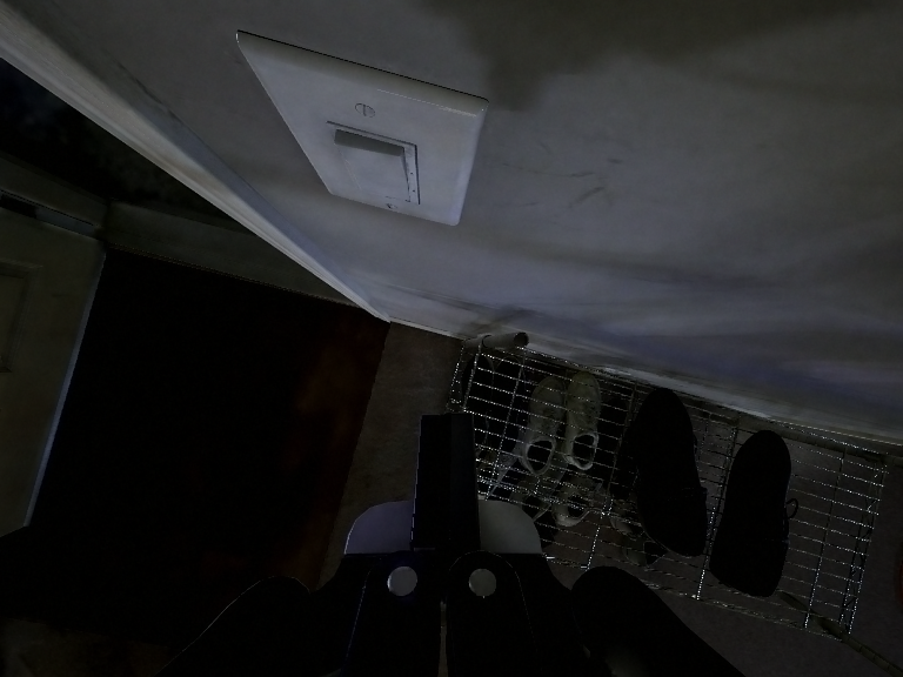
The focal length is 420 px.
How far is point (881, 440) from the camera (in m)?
1.086
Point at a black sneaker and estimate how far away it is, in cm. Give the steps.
Position in the image: (663, 466)
Endpoints: (667, 387), (670, 551)
Span in the image = √((670 − 667)² + (551 − 387)²) = 164 px
Real span ≈ 30.6 cm
Depth = focal length × real span ÷ span in the image = 420 × 30.6 ÷ 164 = 78.4 cm
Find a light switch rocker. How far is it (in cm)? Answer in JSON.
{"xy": [380, 160], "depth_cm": 17.2}
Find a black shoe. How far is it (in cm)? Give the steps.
Position in the image: (757, 488)
Endpoints: (740, 592), (776, 433)
Span in the image = √((776 − 740)² + (592 − 433)²) = 163 px
Real span ≈ 31.0 cm
Depth = focal length × real span ÷ span in the image = 420 × 31.0 ÷ 163 = 79.9 cm
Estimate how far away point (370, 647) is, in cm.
6.1
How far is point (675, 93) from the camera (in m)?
0.112
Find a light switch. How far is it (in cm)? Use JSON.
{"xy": [429, 133], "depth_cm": 14.9}
